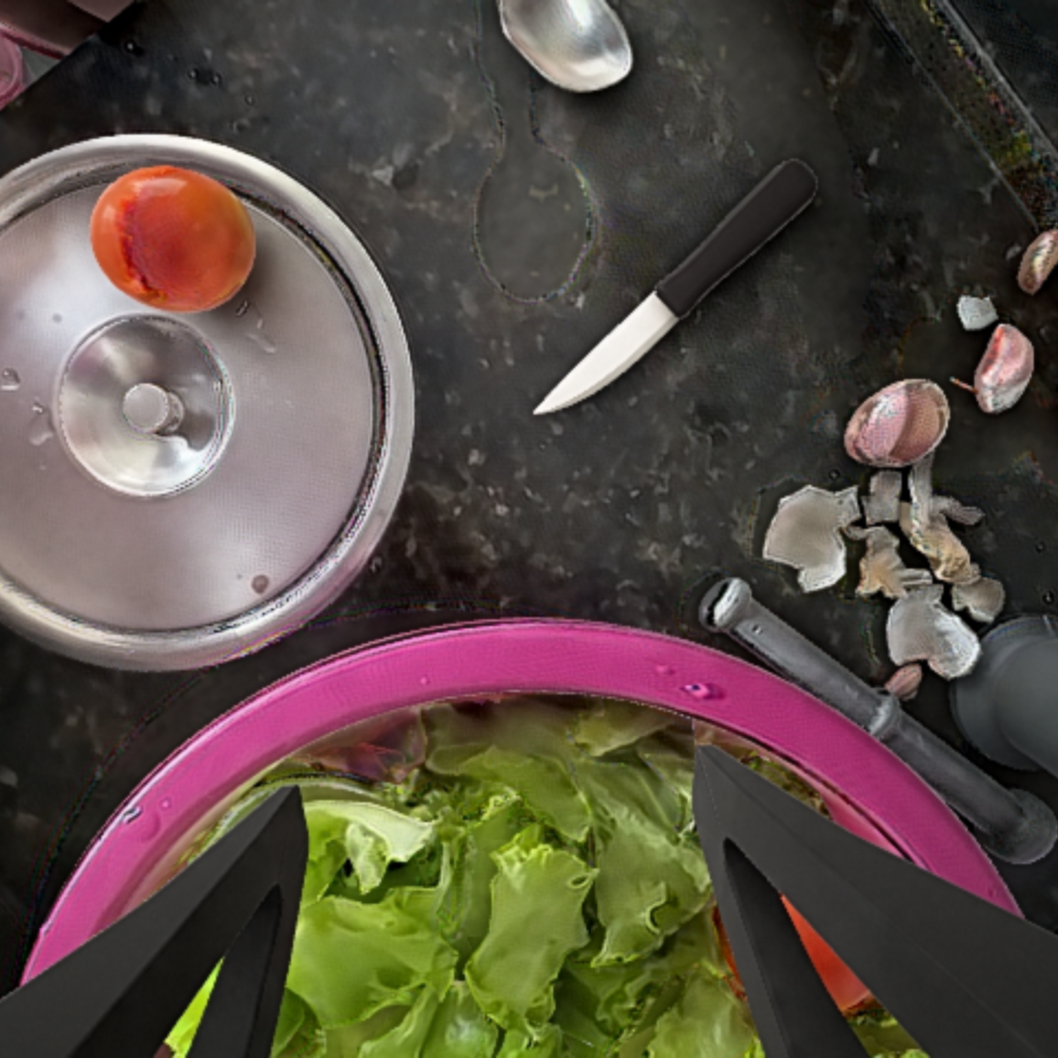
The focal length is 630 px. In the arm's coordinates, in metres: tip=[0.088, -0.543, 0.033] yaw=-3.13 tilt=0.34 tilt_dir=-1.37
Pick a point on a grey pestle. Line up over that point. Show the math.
Grey pestle: at (1001, 816)
Spot straight below the gripper: (510, 686)
Gap right in the picture ≈ 0.183 m
Gap up in the picture ≈ -0.078 m
Picture right, in the arm's axes = (cos(yaw), sin(yaw)) = (cos(-3.13), sin(-3.13)) = (-1.000, -0.012)
Picture up, in the arm's axes = (-sin(yaw), cos(yaw)) = (0.012, -1.000)
Move = gap right × picture right + gap up × picture up = 0.183 × (-1.000, -0.012) + (-0.078) × (0.012, -1.000) = (-0.184, 0.076) m
Target = tip + move = (0.088, -0.543) + (-0.184, 0.076) = (-0.096, -0.467) m
Distance to move = √((-0.184)² + 0.076²) = 0.199 m
Lined up before the move (within 0.02 m)? 0.199 ≥ 0.02, so no
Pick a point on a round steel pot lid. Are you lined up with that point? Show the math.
Round steel pot lid: at (142, 483)
Spot straight below the gripper: (510, 686)
Gap right in the picture ≈ -0.158 m
Gap up in the picture ≈ 0.066 m
Picture right, in the arm's axes = (cos(yaw), sin(yaw)) = (cos(-3.13), sin(-3.13)) = (-1.000, -0.012)
Picture up, in the arm's axes = (-sin(yaw), cos(yaw)) = (0.012, -1.000)
Move = gap right × picture right + gap up × picture up = -0.158 × (-1.000, -0.012) + 0.066 × (0.012, -1.000) = (0.159, -0.064) m
Target = tip + move = (0.088, -0.543) + (0.159, -0.064) = (0.247, -0.607) m
Distance to move = √(0.159² + (-0.064)²) = 0.171 m
Lined up (within 0.02 m)? 0.171 ≥ 0.02, so no
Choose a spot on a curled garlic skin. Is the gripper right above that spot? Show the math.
Curled garlic skin: at (944, 642)
Spot straight below the gripper: (510, 686)
Gap right in the picture ≈ 0.173 m
Gap up in the picture ≈ -0.014 m (as if seen from straight overhead; perspective puts the point's pixel above the landing spot)
Picture right, in the arm's axes = (cos(yaw), sin(yaw)) = (cos(-3.13), sin(-3.13)) = (-1.000, -0.012)
Picture up, in the arm's axes = (-sin(yaw), cos(yaw)) = (0.012, -1.000)
Move = gap right × picture right + gap up × picture up = 0.173 × (-1.000, -0.012) + (-0.014) × (0.012, -1.000) = (-0.173, 0.012) m
Target = tip + move = (0.088, -0.543) + (-0.173, 0.012) = (-0.085, -0.531) m
Distance to move = √((-0.173)² + 0.012²) = 0.173 m
Lined up (within 0.02 m)? 0.173 ≥ 0.02, so no
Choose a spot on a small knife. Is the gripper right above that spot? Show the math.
Small knife: at (580, 384)
Spot straight below the gripper: (510, 686)
Gap right in the picture ≈ 0.031 m
Gap up in the picture ≈ 0.097 m
Picture right, in the arm's axes = (cos(yaw), sin(yaw)) = (cos(-3.13), sin(-3.13)) = (-1.000, -0.012)
Picture up, in the arm's axes = (-sin(yaw), cos(yaw)) = (0.012, -1.000)
Move = gap right × picture right + gap up × picture up = 0.031 × (-1.000, -0.012) + 0.097 × (0.012, -1.000) = (-0.030, -0.097) m
Target = tip + move = (0.088, -0.543) + (-0.030, -0.097) = (0.058, -0.640) m
Distance to move = √((-0.030)² + (-0.097)²) = 0.102 m
Lined up (within 0.02 m)? 0.102 ≥ 0.02, so no
